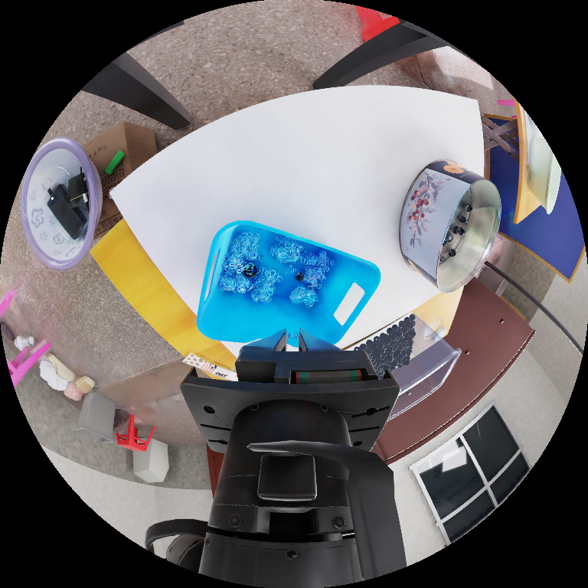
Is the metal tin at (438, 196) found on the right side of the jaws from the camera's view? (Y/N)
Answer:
Y.
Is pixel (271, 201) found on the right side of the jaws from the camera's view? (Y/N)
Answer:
N.
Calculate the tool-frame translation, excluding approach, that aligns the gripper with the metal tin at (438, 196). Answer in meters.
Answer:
Right by 0.160 m / up by 0.141 m.
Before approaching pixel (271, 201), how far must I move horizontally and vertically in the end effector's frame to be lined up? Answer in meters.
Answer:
Left by 0.021 m / up by 0.119 m.
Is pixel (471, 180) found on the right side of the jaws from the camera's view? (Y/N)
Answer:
Y.
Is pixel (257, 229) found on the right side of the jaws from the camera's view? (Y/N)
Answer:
N.
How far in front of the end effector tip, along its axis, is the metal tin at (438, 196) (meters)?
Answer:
~0.034 m.
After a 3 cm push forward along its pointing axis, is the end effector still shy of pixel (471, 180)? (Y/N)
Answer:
N.
